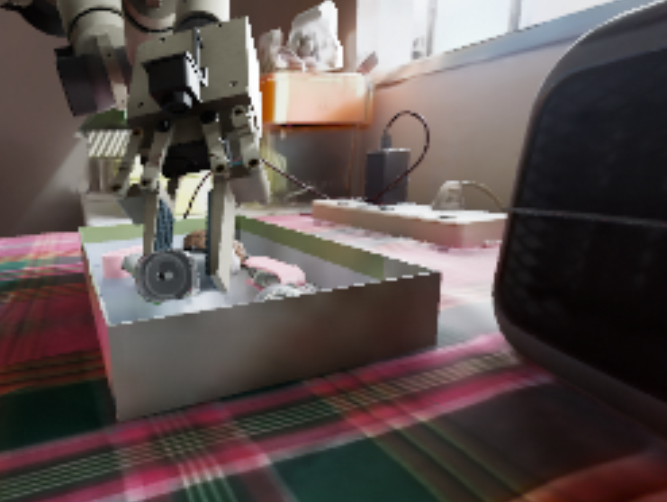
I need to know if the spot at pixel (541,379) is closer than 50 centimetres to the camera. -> Yes
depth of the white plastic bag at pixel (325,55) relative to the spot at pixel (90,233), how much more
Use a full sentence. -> The extra depth of the white plastic bag at pixel (325,55) over the spot at pixel (90,233) is 34.5 centimetres.
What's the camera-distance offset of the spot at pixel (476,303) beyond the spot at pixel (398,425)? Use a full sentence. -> The difference in camera distance, the spot at pixel (476,303) minus the spot at pixel (398,425), is 13.1 centimetres.
